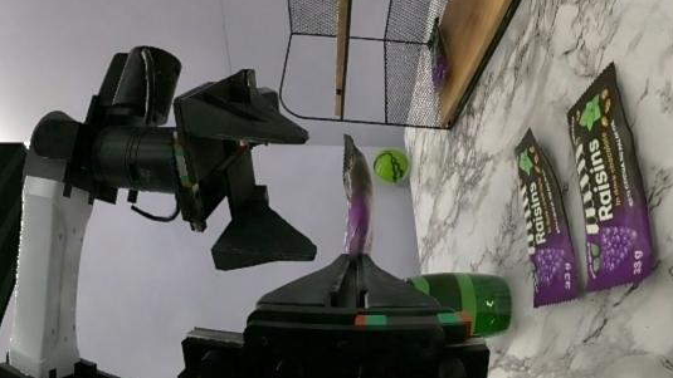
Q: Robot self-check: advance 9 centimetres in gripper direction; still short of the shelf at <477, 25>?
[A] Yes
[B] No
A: [A]
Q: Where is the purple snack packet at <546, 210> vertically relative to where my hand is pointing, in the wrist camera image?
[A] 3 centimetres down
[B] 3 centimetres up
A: [B]
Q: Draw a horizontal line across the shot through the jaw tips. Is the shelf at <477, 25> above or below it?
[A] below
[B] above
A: [B]
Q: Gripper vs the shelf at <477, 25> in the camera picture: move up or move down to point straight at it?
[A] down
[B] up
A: [B]
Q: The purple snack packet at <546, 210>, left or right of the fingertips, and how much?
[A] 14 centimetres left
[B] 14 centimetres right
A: [B]
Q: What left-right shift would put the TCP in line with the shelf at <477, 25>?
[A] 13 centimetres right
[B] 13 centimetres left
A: [A]
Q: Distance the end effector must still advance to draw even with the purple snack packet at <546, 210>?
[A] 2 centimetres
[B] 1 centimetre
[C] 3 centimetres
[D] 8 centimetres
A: [D]
